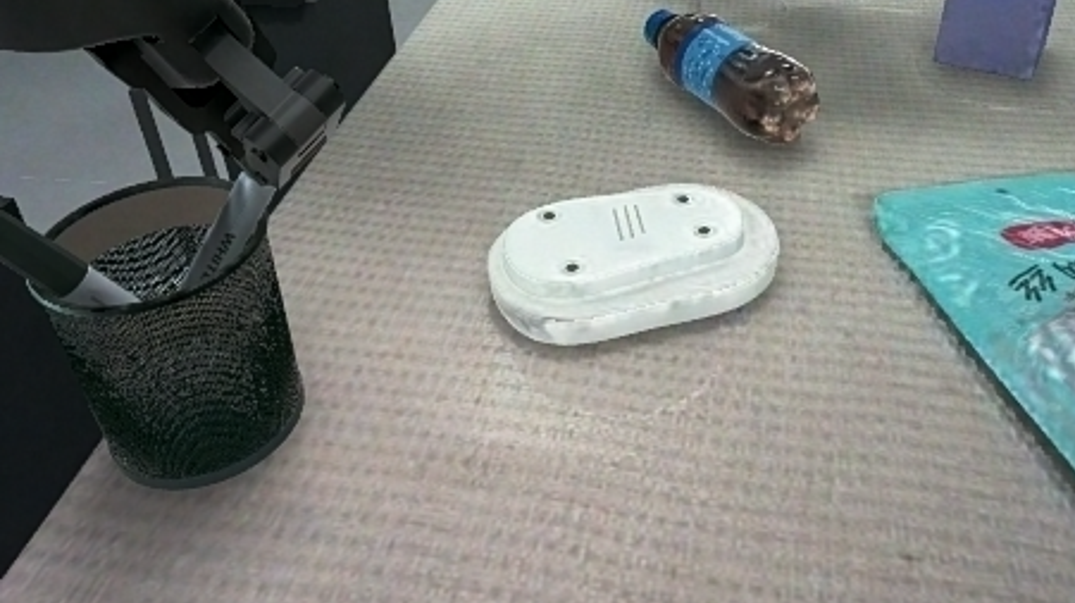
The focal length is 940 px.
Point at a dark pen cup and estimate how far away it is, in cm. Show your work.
Location: (144, 449)
Opposite edges: (119, 191), (254, 466)
Apparent size = √((254 − 119)² + (466 − 191)²) = 306 px
Real size ≈ 13.1 cm
Depth = focal length × real size ÷ apparent size = 940 × 13.1 ÷ 306 = 40.2 cm
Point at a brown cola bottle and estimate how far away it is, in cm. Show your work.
Location: (709, 58)
Opposite edges: (713, 107), (756, 43)
Apparent size = √((756 − 713)² + (107 − 43)²) = 77 px
Real size ≈ 4.9 cm
Depth = focal length × real size ÷ apparent size = 940 × 4.9 ÷ 77 = 59.8 cm
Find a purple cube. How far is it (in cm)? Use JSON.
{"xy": [985, 34], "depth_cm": 67.3}
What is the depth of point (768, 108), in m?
0.580
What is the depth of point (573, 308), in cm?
45.6
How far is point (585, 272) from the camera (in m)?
0.462
